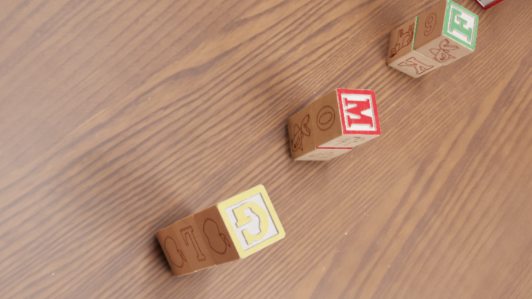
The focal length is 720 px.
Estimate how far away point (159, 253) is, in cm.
43.3
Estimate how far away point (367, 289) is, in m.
0.496
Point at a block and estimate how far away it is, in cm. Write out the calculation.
Pixel: (451, 28)
Endpoints: (418, 17), (474, 47)
Size in pixels = √((474 - 418)² + (47 - 17)²) = 64 px
Actual size ≈ 4.7 cm
Distance from the camera = focal length · actual size / size in pixels = 720 · 4.7 / 64 = 52.9 cm
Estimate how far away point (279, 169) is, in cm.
48.4
